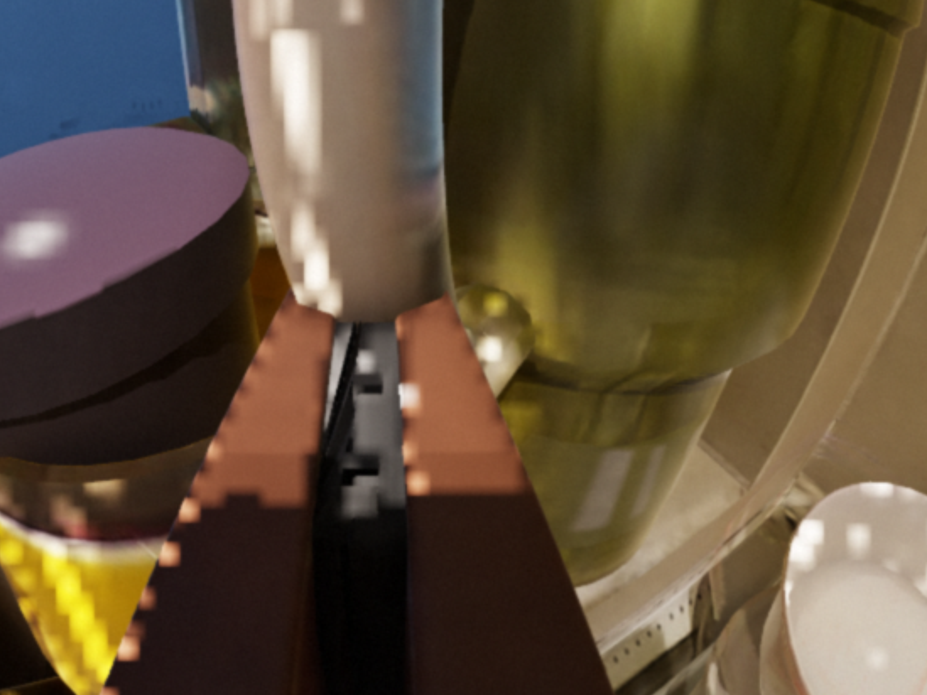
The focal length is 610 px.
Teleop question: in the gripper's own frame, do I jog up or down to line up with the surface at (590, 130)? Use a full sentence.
In the end effector's frame, the vertical direction toward the surface at (590, 130) is up.
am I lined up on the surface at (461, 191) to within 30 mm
Yes.
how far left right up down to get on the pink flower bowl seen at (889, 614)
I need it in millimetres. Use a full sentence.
To center the pink flower bowl seen at (889, 614) on the tool axis, the gripper moves 177 mm to the right and 112 mm down.
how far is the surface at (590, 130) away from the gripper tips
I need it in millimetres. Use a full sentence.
The gap between the jaw tips and the surface at (590, 130) is about 39 mm.
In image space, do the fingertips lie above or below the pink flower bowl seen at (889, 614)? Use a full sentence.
In the 2D image, the fingertips are above the pink flower bowl seen at (889, 614).
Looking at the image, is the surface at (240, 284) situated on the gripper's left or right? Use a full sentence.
Relative to my fingers, the surface at (240, 284) is on my left.
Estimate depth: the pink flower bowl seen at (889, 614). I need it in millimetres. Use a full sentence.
In camera coordinates, the pink flower bowl seen at (889, 614) has a depth of 144 mm.
